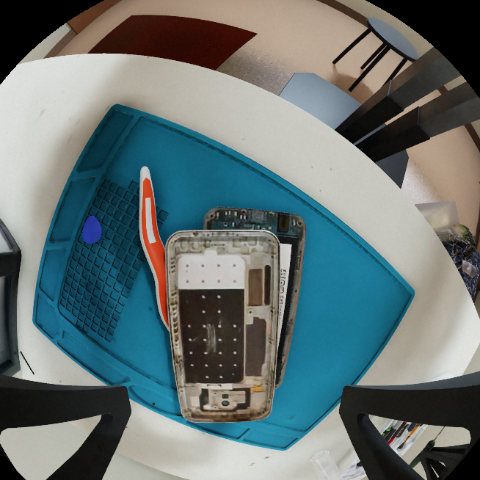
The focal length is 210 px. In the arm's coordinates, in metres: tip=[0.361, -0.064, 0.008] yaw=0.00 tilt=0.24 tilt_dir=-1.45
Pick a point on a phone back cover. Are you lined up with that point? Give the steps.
Phone back cover: pixel (211, 329)
Where the gripper would land: (232, 336)
Gap right in the image ~ -0.014 m
Gap up in the image ~ 0.006 m
Image right, in the arm's axes = (cos(yaw), sin(yaw)) = (cos(0.00), sin(0.00)) = (1.000, 0.000)
Image up, in the arm's axes = (-sin(yaw), cos(yaw)) = (0.000, 1.000)
Move = gap right * image right + gap up * image up = -0.014 * (1.000, 0.000) + 0.006 * (0.000, 1.000) = (-0.014, 0.006) m
Goal = tip + move = (0.361, -0.064) + (-0.014, 0.006) = (0.347, -0.058) m
Distance to move = sqrt((-0.014)**2 + 0.006**2) = 0.015 m
Lined up (within 0.02 m)? 0.015 < 0.02, so yes
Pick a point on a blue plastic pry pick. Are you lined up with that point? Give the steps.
Blue plastic pry pick: pixel (88, 234)
Where the gripper would land: (232, 336)
Gap right in the image ~ -0.110 m
Gap up in the image ~ 0.071 m
Image right, in the arm's axes = (cos(yaw), sin(yaw)) = (cos(0.00), sin(0.00)) = (1.000, 0.000)
Image up, in the arm's axes = (-sin(yaw), cos(yaw)) = (0.000, 1.000)
Move = gap right * image right + gap up * image up = -0.110 * (1.000, 0.000) + 0.071 * (0.000, 1.000) = (-0.110, 0.071) m
Goal = tip + move = (0.361, -0.064) + (-0.110, 0.071) = (0.251, 0.007) m
Distance to move = sqrt((-0.110)**2 + 0.071**2) = 0.131 m
Lined up (within 0.02 m)? 0.131 >= 0.02, so no
